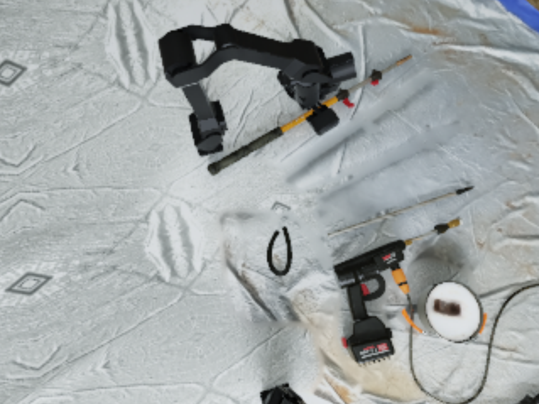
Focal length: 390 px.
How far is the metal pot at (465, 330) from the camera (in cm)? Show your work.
True size ~ 13.7 cm
Edge pixels: (430, 332), (473, 290)
Size in the image = sqrt((473 - 430)**2 + (332 - 290)**2) = 60 px
Distance from the camera = focal length * true size / size in the image = 390 * 13.7 / 60 = 89.0 cm
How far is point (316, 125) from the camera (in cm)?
90.2
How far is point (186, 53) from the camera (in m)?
0.633
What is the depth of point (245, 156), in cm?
99.9
